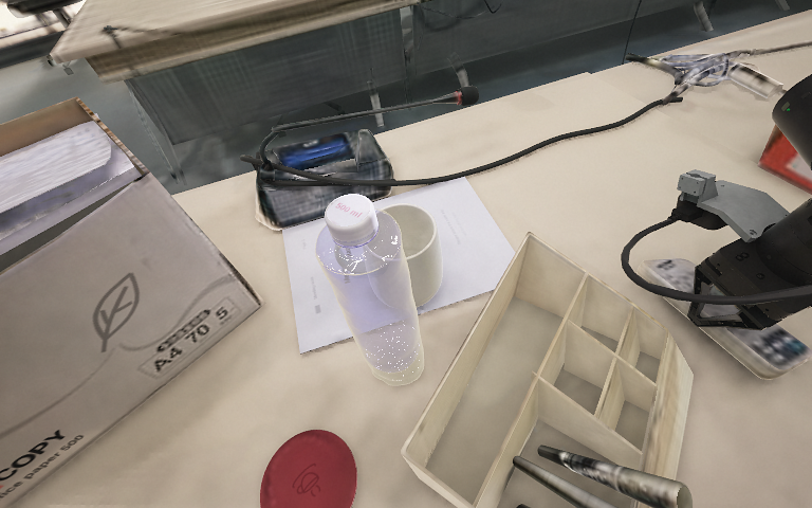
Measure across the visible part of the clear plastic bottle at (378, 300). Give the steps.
Physical size ≈ 5.4 cm
Endpoints: (342, 312), (412, 289)
Size in the image = √((412 − 342)² + (312 − 289)²) = 74 px
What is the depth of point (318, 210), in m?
0.55
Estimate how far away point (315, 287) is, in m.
0.47
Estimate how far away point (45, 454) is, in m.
0.34
